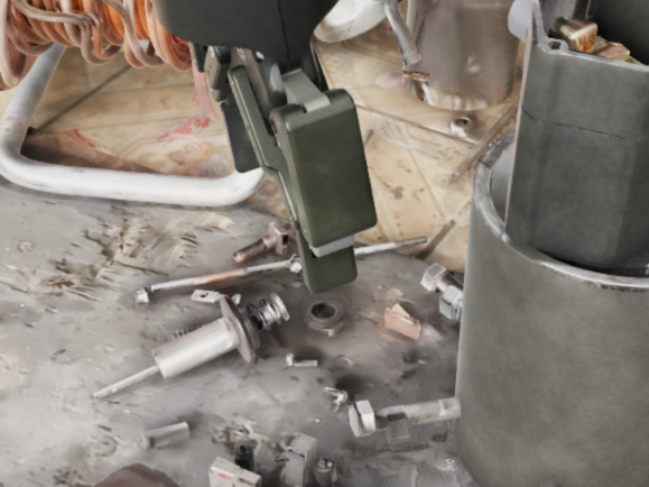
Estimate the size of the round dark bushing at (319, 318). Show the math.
Physical span ≈ 2.5 cm
Edge pixels: (304, 318), (348, 318)
Span in pixels = 348 - 304 = 44 px
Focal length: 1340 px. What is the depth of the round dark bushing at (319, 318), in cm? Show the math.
Distance from the camera = focal length × physical span / span in pixels = 1340 × 2.5 / 44 = 76.1 cm
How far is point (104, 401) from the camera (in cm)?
73.3
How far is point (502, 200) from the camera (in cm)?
66.9
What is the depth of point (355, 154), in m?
0.493
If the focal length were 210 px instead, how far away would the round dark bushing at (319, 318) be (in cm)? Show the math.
Distance from the camera = focal length × physical span / span in pixels = 210 × 2.5 / 44 = 11.9 cm
